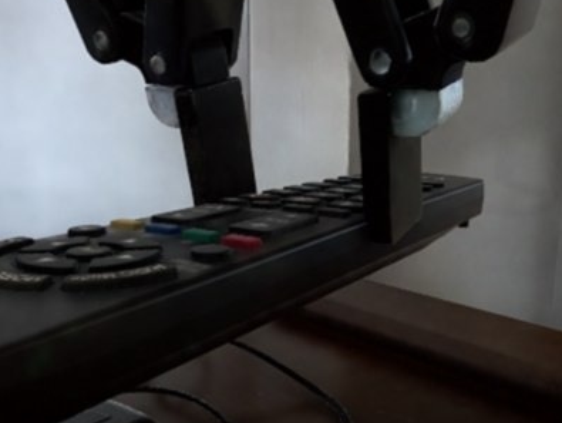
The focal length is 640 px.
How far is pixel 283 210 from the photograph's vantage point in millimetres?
164

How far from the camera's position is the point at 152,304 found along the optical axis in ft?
0.322

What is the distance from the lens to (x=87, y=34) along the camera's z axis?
0.179m

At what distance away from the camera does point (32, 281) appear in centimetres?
9.9

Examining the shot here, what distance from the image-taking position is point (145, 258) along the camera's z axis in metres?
0.113

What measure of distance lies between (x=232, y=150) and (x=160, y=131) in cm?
31.6

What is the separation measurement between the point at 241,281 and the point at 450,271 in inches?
62.69

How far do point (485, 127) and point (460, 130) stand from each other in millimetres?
75

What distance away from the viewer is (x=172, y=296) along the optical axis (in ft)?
0.333

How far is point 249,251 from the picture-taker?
0.124 meters

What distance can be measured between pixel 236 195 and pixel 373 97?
0.199 ft

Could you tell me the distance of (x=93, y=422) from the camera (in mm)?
190

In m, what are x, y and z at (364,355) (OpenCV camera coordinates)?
(0.046, 0.079, 0.344)

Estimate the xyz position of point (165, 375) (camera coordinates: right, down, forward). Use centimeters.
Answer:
(-5.7, 8.3, 32.3)
